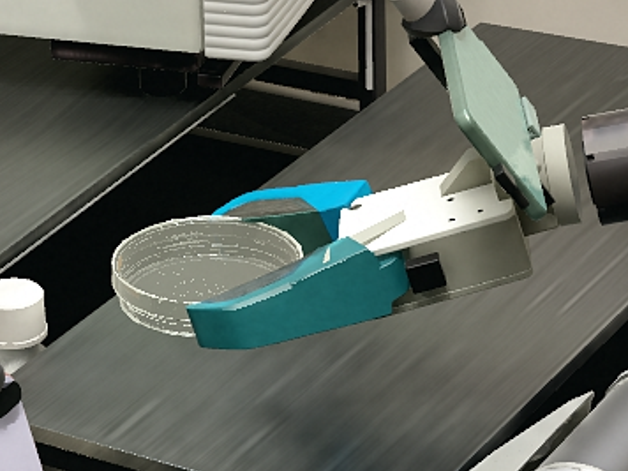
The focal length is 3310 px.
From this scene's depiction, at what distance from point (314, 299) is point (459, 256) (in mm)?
78

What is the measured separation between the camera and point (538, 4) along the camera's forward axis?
7.696 feet

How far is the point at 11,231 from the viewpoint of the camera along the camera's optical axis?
190.7cm

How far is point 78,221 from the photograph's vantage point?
2.288 m

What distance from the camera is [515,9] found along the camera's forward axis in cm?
235.7

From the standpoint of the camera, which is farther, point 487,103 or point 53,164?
point 53,164

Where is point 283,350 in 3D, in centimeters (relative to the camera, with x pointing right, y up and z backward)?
(-1.7, -6.3, -180.8)

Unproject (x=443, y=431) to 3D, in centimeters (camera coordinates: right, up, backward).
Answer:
(6.8, -10.2, -172.7)

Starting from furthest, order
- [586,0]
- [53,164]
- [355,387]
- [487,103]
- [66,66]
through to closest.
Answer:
[586,0]
[66,66]
[53,164]
[355,387]
[487,103]

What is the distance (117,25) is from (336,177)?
0.168 m

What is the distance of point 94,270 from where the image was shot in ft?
7.290

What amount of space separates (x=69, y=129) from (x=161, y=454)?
14.60 inches

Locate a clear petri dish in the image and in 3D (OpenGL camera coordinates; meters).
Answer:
[143, 318], at (-0.088, -0.043, -1.716)

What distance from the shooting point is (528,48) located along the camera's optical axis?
7.097 feet

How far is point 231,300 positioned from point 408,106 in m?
0.434

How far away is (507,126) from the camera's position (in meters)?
1.663

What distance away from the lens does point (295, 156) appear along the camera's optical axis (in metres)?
2.340
